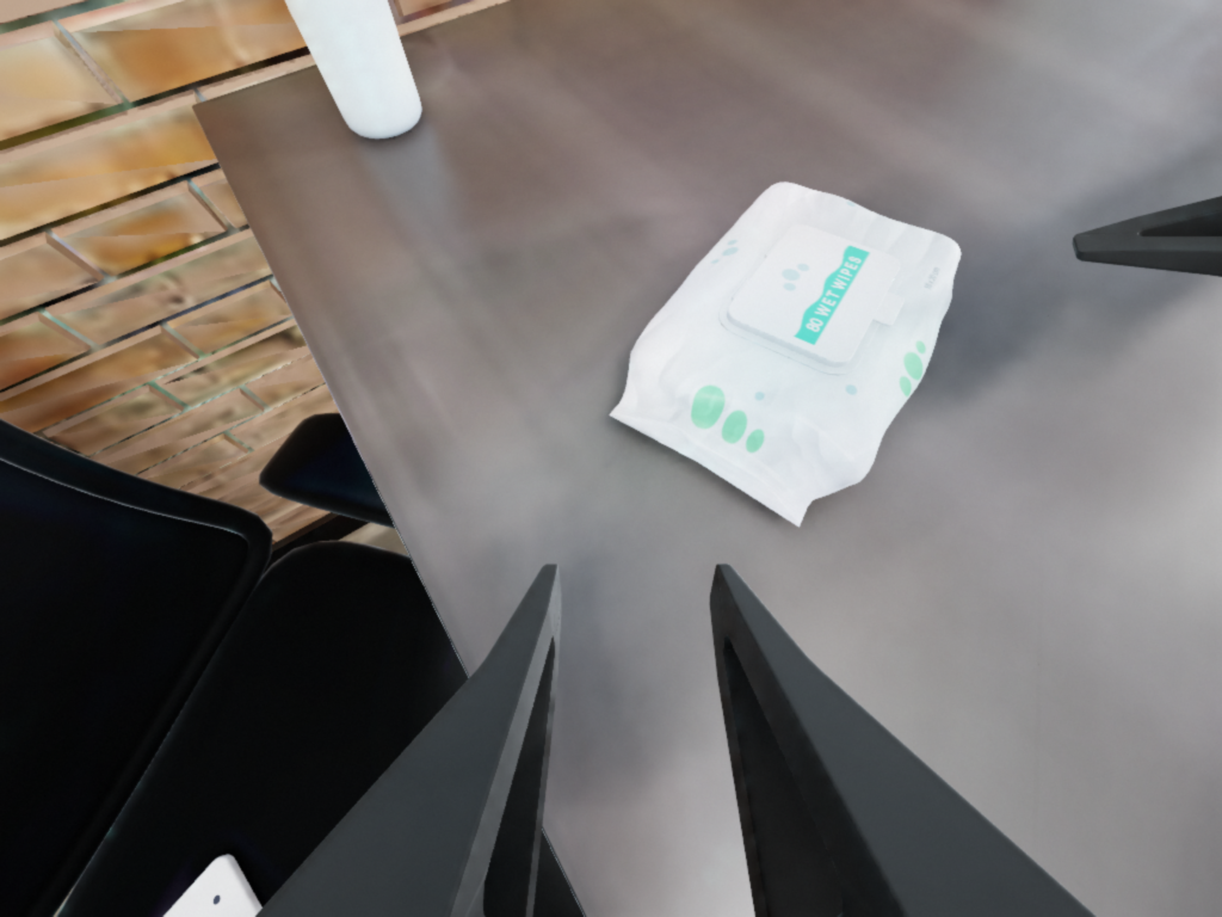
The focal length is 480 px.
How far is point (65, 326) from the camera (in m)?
0.501
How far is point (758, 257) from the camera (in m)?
0.254
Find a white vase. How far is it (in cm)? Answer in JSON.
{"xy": [377, 105], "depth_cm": 36.0}
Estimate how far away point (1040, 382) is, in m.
0.268
